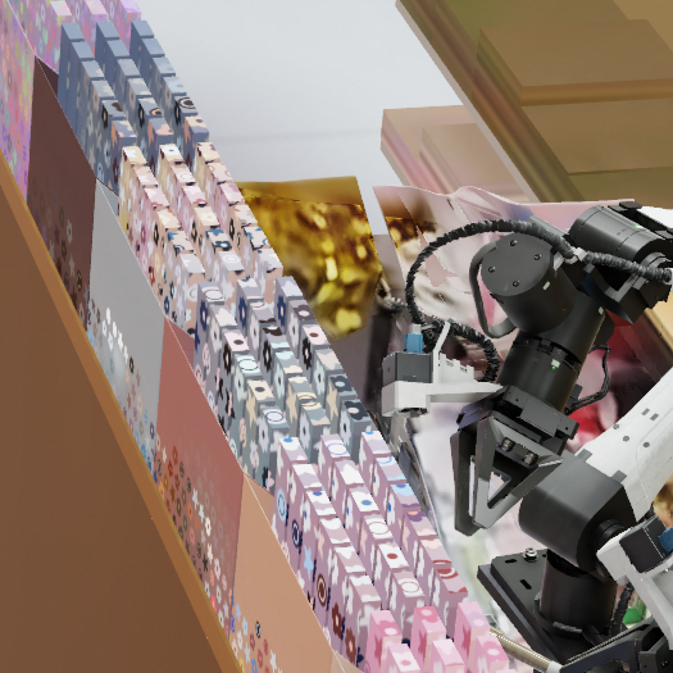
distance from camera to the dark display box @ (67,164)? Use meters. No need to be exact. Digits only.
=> 3.1
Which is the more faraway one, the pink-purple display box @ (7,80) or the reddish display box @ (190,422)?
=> pink-purple display box
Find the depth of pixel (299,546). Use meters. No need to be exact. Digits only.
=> 2.6
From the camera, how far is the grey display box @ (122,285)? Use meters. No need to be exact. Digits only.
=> 3.0
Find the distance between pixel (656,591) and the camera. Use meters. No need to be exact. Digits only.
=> 2.8
